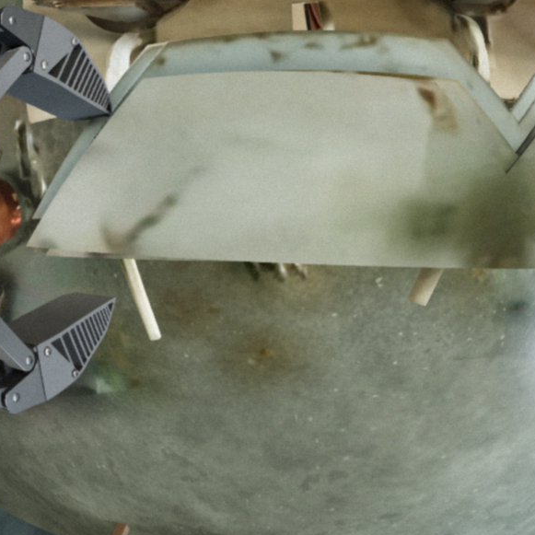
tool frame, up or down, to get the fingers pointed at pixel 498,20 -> up
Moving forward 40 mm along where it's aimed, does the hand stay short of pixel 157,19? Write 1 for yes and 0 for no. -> 0
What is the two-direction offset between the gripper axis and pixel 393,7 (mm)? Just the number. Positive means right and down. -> 157, -115
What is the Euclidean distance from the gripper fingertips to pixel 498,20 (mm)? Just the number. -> 253
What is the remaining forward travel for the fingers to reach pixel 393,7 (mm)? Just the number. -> 12
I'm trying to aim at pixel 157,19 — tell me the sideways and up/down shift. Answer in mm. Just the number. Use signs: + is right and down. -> 17, -116
